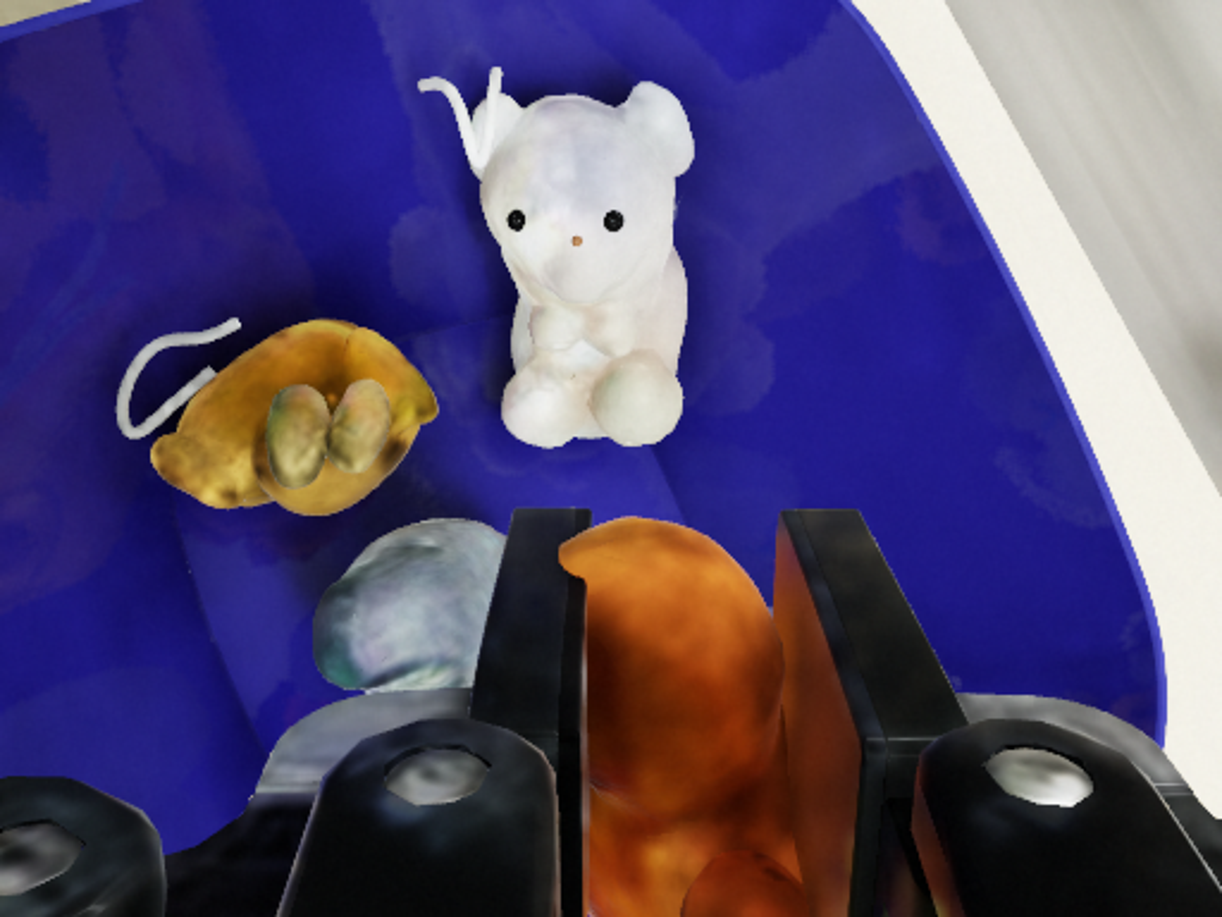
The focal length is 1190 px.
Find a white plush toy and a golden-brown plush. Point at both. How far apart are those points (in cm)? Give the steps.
White plush toy: at (566, 232), depth ~ 22.1 cm
Golden-brown plush: at (309, 423), depth ~ 19.8 cm
Difference across the image ~ 5.6 cm
Depth difference = 22.1 - 19.8 = 2.3 cm
Total distance = sqrt(difference across the image**2 + depth difference**2) = sqrt(5.6**2 + 2.3**2) = 6.1 cm
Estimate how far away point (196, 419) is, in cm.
22.0
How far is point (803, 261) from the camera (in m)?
0.25
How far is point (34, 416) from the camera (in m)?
0.21
